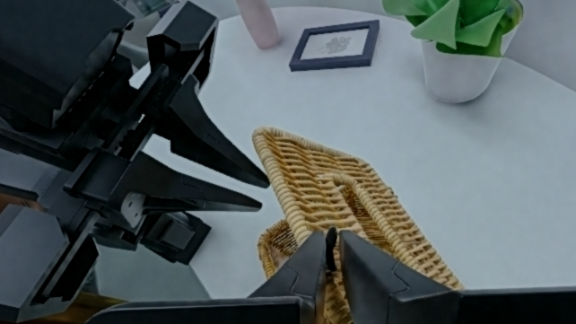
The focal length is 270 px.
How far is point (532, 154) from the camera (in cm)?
32.4
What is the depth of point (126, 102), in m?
0.166
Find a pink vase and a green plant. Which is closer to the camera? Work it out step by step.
Pink vase: at (251, 13), depth ~ 52.9 cm
Green plant: at (444, 18), depth ~ 25.8 cm
Depths: 25.8 < 52.9
Closer to the camera: green plant
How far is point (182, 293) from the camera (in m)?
1.211
